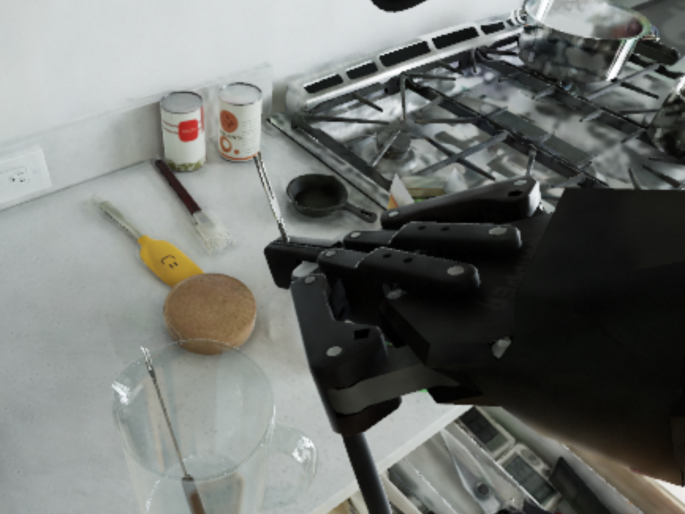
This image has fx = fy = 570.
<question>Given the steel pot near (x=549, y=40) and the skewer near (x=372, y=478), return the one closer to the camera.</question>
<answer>skewer</answer>
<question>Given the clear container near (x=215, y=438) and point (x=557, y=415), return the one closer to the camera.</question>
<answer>point (x=557, y=415)</answer>
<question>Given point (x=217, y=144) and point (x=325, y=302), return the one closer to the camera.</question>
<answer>point (x=325, y=302)</answer>
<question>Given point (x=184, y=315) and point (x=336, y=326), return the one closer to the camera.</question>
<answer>point (x=336, y=326)</answer>
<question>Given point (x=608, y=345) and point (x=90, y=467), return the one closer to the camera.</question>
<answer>point (x=608, y=345)</answer>
